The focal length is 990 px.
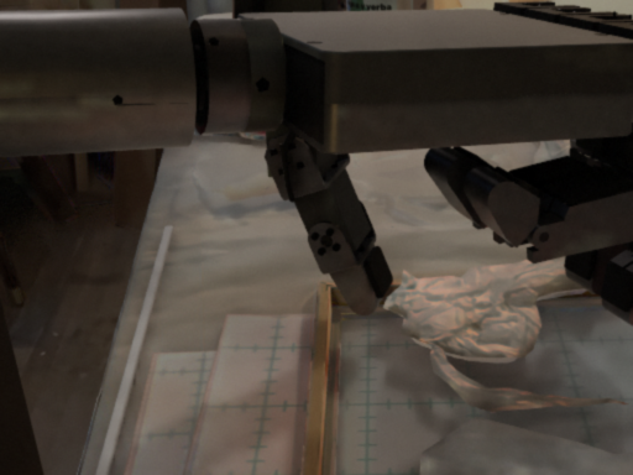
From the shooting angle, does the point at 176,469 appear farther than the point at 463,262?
No

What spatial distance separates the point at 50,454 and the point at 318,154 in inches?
60.94

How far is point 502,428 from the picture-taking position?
40.7cm

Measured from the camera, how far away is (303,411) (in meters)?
0.47

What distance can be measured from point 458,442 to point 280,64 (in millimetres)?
168

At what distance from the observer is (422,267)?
1.945 ft

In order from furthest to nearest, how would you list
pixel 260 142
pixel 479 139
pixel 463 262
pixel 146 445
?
pixel 260 142
pixel 463 262
pixel 146 445
pixel 479 139

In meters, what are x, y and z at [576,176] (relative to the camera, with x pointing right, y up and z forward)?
(0.105, 0.025, 0.401)

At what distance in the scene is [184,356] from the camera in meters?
0.52

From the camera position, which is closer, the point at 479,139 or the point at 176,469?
the point at 479,139

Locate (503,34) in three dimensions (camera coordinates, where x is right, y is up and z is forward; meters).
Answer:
(0.069, 0.075, 0.367)

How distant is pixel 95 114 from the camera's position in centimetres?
33.5

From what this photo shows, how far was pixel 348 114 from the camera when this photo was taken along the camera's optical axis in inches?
12.69

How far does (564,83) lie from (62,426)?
1747 mm

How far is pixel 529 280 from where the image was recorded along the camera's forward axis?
52.0 cm

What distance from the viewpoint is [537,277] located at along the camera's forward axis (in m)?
0.52

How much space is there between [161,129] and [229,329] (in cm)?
21.2
